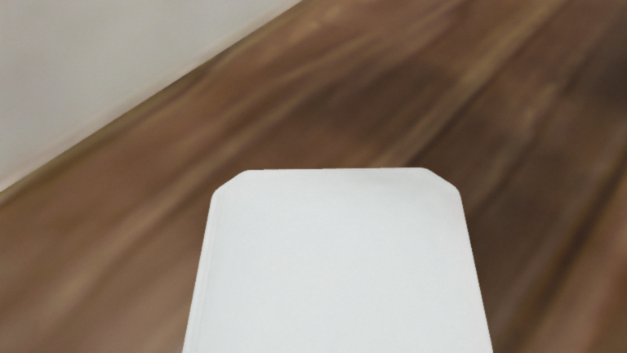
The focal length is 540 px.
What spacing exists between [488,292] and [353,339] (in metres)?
0.087

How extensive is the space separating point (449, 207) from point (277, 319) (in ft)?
0.126

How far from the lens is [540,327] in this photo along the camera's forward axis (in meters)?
0.149

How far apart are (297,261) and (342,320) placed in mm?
13

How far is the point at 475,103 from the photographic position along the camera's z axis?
0.211 m

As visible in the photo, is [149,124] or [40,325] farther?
[149,124]

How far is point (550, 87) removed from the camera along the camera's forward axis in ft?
0.713

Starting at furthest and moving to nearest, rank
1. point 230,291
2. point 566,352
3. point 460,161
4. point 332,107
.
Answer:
point 332,107, point 460,161, point 566,352, point 230,291

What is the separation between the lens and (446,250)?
9.4cm

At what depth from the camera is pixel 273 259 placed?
0.093 meters

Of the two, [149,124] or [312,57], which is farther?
[312,57]

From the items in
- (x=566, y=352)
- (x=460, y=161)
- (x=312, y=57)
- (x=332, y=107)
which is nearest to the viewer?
(x=566, y=352)

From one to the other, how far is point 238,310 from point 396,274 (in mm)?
27

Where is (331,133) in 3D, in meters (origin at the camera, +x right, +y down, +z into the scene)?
(0.007, -0.016, 0.202)

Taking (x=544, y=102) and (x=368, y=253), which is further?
(x=544, y=102)

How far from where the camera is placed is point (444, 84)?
0.219 m

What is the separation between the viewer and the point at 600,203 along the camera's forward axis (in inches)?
6.99

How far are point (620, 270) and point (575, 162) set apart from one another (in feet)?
0.144

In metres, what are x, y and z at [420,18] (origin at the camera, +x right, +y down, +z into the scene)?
(0.050, -0.074, 0.252)

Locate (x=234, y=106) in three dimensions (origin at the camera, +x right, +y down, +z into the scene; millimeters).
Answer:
(-31, -28, 213)

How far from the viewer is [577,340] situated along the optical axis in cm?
14.6

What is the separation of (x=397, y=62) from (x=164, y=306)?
0.138 meters

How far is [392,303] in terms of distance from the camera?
0.087m
